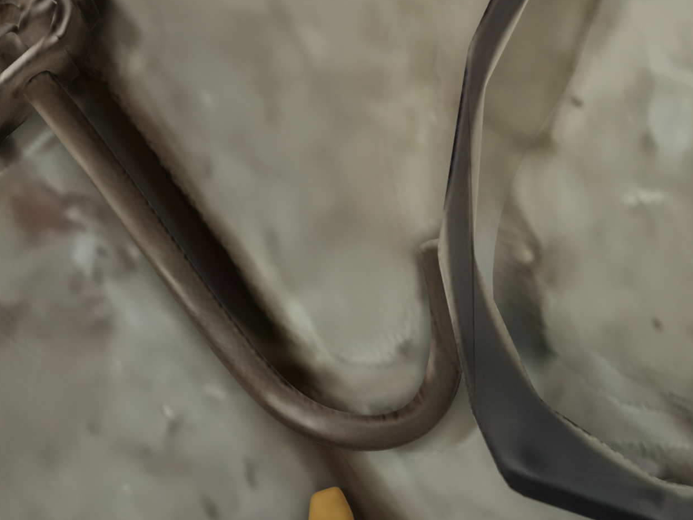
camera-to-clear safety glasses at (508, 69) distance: 49 cm
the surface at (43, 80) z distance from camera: 49 cm
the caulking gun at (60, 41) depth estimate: 48 cm
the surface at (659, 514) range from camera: 45 cm
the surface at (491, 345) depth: 46 cm
